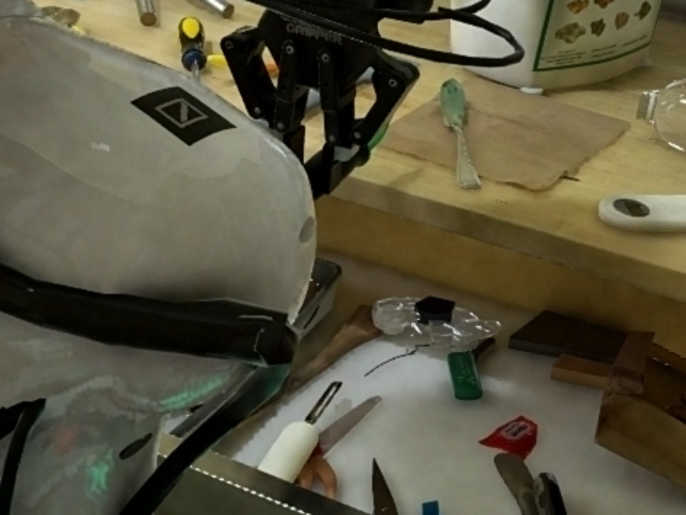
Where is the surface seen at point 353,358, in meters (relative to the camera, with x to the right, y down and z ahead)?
(0.010, 0.090, 1.090)

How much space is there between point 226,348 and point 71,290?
5.0cm

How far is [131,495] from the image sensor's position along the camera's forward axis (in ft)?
1.548

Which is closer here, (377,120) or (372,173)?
(377,120)

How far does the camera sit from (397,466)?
0.957 meters

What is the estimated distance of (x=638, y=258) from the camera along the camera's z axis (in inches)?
34.99

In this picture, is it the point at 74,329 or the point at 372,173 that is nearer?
the point at 74,329

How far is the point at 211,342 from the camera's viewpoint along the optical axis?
331mm

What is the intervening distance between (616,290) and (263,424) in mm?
366

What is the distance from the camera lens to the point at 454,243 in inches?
47.11

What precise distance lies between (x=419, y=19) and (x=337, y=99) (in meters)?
0.143

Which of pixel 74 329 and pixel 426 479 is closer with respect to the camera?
pixel 74 329

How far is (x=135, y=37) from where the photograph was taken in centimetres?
122.9

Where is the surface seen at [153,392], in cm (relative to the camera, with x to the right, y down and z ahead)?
(-5.7, 4.0, 36.7)

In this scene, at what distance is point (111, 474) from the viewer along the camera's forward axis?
44.7 centimetres

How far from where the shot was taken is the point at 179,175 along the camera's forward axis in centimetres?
34.7

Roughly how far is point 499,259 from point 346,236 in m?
0.167
